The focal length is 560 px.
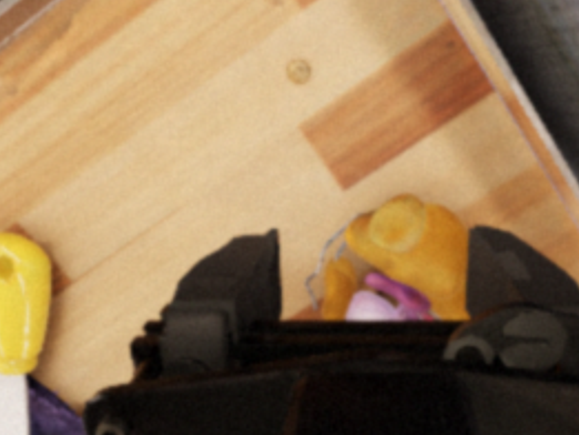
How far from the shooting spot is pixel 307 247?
215mm

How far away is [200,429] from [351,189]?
0.121m

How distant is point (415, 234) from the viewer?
181 millimetres

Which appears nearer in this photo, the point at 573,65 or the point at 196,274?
the point at 196,274

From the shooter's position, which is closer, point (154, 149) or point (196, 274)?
point (196, 274)

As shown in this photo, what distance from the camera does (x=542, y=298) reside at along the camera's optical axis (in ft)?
0.338

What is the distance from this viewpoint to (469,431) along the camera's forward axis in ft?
0.250

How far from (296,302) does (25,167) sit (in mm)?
110

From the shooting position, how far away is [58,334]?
0.241 meters

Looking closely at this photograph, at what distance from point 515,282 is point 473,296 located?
0.102 ft

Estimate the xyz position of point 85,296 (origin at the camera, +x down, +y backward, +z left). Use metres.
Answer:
(0.031, -0.234, 0.078)

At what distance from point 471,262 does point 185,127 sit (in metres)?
0.114

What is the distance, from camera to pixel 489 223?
20.2 cm

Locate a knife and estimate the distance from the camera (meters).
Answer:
(23, 274), 0.217 meters

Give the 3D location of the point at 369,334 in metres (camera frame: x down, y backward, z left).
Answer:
(0.025, -0.117, -0.017)

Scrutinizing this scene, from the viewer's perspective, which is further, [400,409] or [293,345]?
[293,345]

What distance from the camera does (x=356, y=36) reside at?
18.8cm

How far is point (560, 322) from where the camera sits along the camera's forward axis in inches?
3.69
